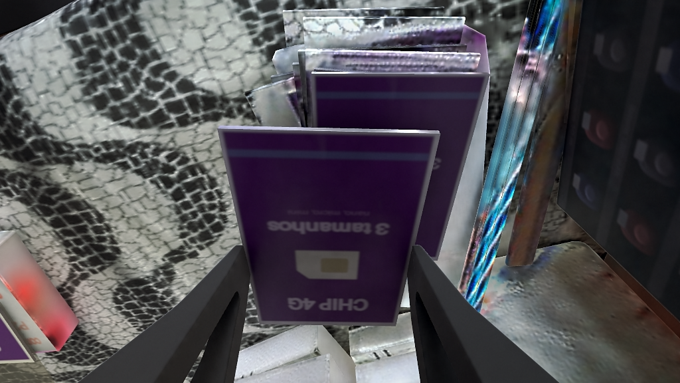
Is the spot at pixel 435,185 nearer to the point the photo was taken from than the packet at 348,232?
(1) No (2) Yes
(1) No
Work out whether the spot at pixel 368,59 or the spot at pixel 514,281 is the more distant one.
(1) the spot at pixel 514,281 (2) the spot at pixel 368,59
(1) the spot at pixel 514,281
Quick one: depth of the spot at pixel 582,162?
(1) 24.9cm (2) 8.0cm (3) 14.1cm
(3) 14.1cm
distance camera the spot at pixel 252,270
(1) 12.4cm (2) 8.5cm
(1) 12.4cm
